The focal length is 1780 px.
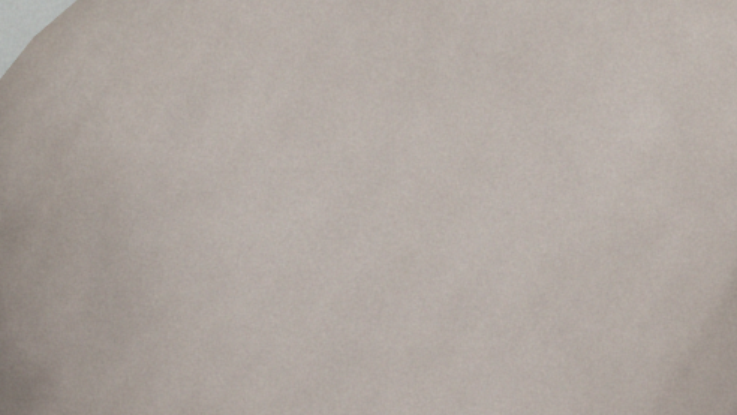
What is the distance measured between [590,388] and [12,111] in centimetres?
2.5

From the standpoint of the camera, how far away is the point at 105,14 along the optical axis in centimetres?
6.8

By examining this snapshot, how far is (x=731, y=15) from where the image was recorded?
0.068 metres

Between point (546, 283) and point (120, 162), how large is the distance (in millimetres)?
16

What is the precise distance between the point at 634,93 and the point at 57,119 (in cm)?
2.1

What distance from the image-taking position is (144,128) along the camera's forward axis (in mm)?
63

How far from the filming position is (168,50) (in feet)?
0.213

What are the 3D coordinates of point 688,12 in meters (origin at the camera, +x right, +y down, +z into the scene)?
(0.012, -0.007, 0.067)

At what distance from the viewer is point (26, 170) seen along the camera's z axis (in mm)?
64

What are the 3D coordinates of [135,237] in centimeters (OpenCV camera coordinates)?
(-0.8, 0.1, 6.0)

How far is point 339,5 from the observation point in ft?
0.212

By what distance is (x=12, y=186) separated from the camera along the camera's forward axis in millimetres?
64

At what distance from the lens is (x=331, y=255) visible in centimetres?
5.8

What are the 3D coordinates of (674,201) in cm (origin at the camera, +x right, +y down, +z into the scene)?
(1.0, 0.0, 6.1)

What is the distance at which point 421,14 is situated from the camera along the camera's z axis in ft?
0.210
